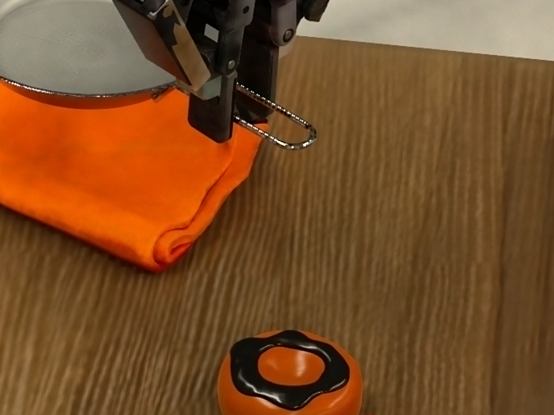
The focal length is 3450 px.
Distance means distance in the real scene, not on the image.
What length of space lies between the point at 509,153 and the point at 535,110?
1.53 inches

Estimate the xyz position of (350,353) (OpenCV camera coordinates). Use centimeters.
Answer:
(3.2, 6.4, 151.1)

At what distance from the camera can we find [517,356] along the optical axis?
151.5 cm

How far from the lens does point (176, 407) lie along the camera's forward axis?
1.476 meters

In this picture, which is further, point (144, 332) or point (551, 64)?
point (551, 64)

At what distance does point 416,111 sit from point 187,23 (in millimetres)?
220

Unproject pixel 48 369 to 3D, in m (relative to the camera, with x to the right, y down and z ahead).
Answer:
(-0.099, 0.070, 1.492)

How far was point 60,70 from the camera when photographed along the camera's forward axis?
155.0 cm

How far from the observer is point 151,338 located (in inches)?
59.53

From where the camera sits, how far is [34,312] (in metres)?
1.522

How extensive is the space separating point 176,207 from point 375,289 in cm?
9.8

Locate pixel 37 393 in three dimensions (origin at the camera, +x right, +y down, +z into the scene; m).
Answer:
(-0.103, 0.080, 1.479)

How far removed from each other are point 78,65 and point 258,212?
0.110 metres

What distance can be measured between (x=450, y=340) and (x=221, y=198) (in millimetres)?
129

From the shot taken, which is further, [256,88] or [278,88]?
[278,88]

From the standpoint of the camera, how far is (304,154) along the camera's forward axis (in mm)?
1625

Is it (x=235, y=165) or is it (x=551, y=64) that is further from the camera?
(x=551, y=64)

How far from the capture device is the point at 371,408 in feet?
4.864

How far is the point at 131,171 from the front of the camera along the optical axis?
5.177 feet

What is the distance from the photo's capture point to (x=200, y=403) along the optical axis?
147.9 centimetres

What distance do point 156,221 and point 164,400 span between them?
102mm
